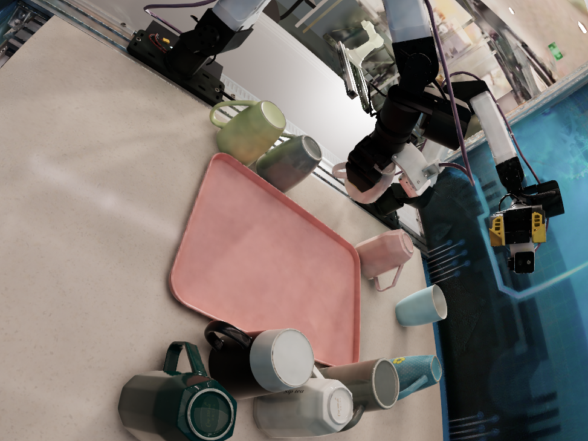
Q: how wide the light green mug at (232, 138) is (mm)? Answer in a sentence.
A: That'd be about 116 millimeters.
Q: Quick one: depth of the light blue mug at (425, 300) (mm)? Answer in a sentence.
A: The light blue mug at (425, 300) sits about 665 millimeters away.
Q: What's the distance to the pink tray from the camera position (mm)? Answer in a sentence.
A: It's roughly 554 millimeters from the lens.
